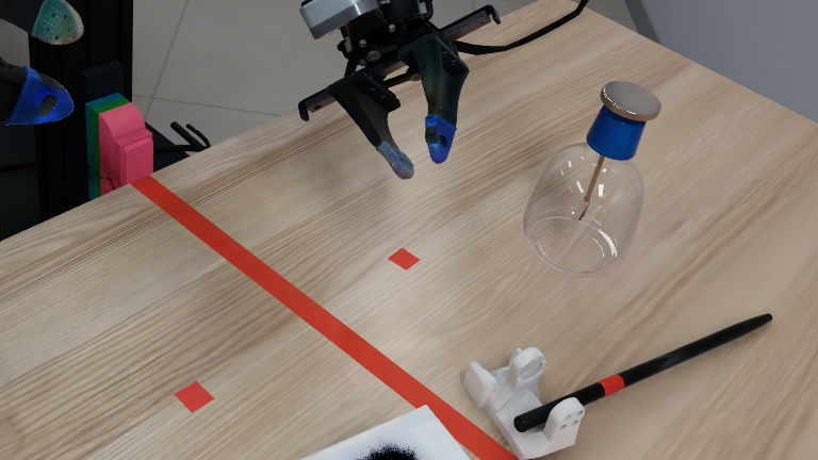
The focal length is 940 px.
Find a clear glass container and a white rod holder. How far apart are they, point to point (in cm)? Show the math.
Clear glass container: pixel (578, 236), depth: about 74.8 cm
White rod holder: pixel (501, 405), depth: about 64.3 cm
Difference in the image plane: about 13.5 cm
Depth difference = 74.8 - 64.3 = 10.5 cm
Distance = sqrt(difference in the image plane^2 + depth difference^2) = sqrt(13.5^2 + 10.5^2) = 17.1 cm
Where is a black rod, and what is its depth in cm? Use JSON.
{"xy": [604, 387], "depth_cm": 65.3}
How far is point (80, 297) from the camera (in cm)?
67.2
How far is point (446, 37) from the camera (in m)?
0.673
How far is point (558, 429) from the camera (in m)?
0.601
